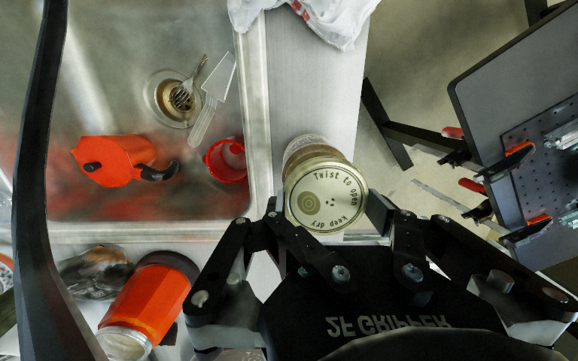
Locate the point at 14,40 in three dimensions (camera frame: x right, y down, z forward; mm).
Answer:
(-422, -216, 291)

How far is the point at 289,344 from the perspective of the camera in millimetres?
56

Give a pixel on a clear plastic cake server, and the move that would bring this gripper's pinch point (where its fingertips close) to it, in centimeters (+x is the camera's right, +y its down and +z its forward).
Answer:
(217, 85), offset (-17.2, -20.4, 20.9)

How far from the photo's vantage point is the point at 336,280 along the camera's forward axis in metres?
0.065

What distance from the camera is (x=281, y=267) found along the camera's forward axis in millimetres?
103

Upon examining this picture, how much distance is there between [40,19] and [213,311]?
56.6 cm

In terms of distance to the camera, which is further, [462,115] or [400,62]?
[400,62]

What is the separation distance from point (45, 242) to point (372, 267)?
0.100m

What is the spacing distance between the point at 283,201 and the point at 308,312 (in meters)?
0.079

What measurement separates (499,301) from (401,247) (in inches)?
1.40

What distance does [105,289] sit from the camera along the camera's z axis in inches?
11.86

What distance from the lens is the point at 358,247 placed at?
0.092 metres

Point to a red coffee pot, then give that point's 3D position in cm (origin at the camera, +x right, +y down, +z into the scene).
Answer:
[126,163], at (-30.5, -3.2, 35.7)

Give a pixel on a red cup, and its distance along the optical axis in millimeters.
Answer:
[214,160], 402 millimeters

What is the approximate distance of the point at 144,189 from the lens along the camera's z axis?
0.419m

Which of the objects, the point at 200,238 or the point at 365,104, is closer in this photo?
the point at 200,238

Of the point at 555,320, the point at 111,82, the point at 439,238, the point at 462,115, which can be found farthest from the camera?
the point at 111,82

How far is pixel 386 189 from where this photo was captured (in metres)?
1.322

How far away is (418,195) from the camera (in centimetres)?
134.1

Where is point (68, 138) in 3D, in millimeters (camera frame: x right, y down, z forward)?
(-416, -80, 358)
